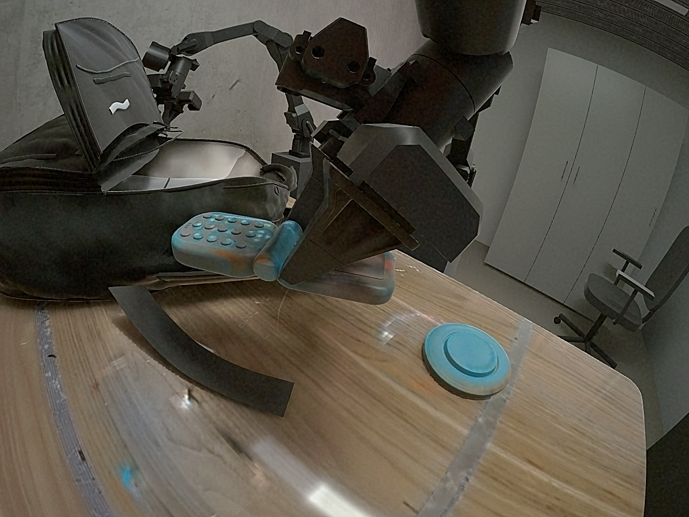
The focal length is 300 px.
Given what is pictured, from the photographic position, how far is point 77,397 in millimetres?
155

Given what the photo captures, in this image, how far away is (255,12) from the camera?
0.96 meters

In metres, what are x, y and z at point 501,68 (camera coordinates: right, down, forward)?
(0.098, -0.118, 0.142)

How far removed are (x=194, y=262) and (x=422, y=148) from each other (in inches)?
6.31

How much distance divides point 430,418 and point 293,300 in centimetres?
18.3

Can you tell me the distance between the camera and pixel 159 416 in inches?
6.74

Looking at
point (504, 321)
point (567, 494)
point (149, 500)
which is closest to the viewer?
point (149, 500)

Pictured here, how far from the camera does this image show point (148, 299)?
0.24 metres

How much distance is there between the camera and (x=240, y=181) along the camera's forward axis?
0.31 meters

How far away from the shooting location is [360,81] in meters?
0.13

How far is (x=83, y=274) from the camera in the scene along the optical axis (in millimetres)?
214

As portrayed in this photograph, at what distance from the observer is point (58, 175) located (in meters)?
0.21

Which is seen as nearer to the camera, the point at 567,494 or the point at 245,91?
the point at 567,494

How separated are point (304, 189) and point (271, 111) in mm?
1309

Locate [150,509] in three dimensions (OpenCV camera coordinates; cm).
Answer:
(-12.0, 15.5, 11.1)

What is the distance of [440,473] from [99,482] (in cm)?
24.0

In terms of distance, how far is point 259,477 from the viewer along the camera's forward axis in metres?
0.15

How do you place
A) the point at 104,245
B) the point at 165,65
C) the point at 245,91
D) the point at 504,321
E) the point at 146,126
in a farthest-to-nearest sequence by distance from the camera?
1. the point at 245,91
2. the point at 165,65
3. the point at 146,126
4. the point at 504,321
5. the point at 104,245

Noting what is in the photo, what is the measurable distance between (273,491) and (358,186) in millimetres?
188

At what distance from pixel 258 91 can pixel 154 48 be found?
29.98 inches

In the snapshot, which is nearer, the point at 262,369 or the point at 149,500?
the point at 149,500

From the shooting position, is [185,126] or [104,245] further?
[185,126]

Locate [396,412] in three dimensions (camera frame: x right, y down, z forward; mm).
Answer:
(42, 124, 216)
